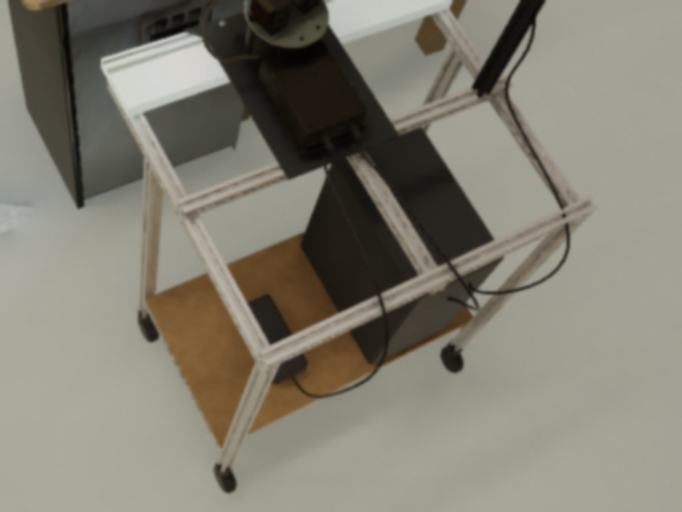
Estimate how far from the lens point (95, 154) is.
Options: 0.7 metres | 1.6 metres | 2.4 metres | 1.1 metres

1.6 metres

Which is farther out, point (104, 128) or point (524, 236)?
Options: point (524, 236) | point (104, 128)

point (104, 128)

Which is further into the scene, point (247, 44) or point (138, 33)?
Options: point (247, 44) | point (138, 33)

point (138, 33)

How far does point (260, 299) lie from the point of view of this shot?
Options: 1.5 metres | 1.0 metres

1.5 metres

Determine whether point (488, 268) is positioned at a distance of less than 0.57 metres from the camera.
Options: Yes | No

No

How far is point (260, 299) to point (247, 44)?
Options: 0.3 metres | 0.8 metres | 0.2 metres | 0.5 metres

0.5 metres

